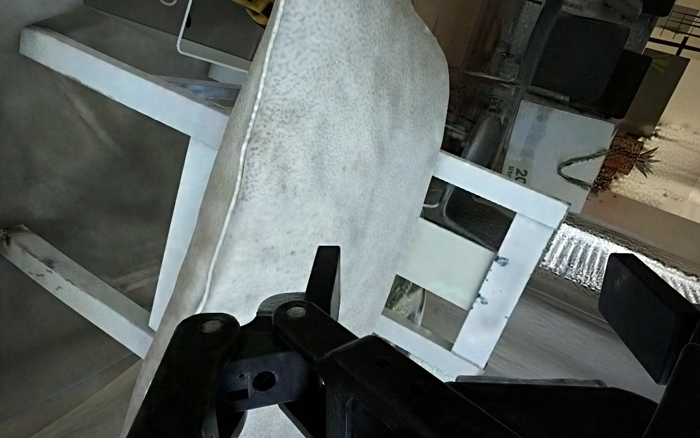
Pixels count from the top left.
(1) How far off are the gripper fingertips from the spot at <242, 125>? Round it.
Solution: My estimate: 7 inches.
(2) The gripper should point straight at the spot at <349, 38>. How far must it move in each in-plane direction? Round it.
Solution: 2 inches to the left and 3 inches up, roughly.
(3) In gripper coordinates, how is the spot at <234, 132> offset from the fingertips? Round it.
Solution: Should be 5 inches to the left, 1 inch up and 5 inches forward.
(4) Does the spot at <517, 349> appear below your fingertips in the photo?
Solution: Yes.
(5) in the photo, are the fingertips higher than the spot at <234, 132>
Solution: No.
